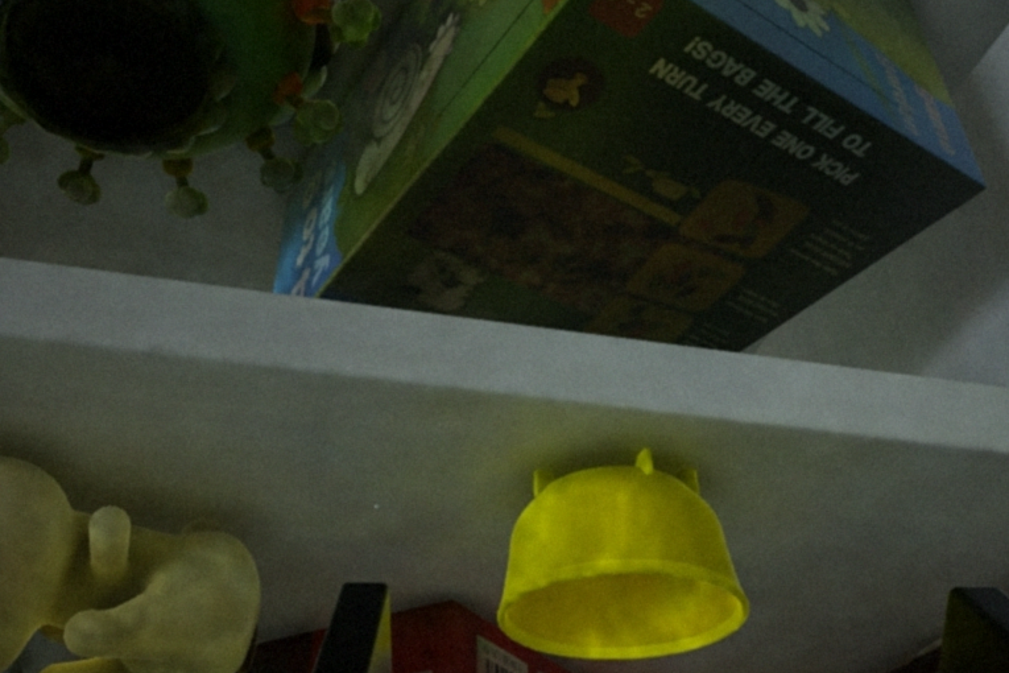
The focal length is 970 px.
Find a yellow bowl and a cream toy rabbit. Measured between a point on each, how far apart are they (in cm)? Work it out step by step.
Yellow bowl: at (591, 558), depth ≈ 21.4 cm
Cream toy rabbit: at (148, 630), depth ≈ 22.8 cm
Gap across the image ≈ 10.3 cm
Depth gap = 22.8 − 21.4 = 1.4 cm
Distance = √(gap across the image² + depth gap²) = √(10.3² + 1.4²) = 10.4 cm
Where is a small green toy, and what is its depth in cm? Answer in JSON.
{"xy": [83, 184], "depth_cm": 48.0}
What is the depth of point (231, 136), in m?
0.459
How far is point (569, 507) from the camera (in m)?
0.225
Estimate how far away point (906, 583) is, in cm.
30.5
